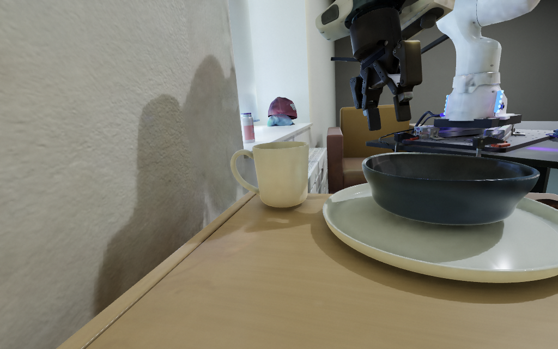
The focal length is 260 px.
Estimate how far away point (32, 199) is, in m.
0.250
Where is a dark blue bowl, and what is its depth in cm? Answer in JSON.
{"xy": [475, 201], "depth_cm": 25.5}
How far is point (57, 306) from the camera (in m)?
0.270
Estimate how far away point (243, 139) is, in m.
0.923
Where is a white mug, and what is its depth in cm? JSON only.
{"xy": [275, 179], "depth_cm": 39.0}
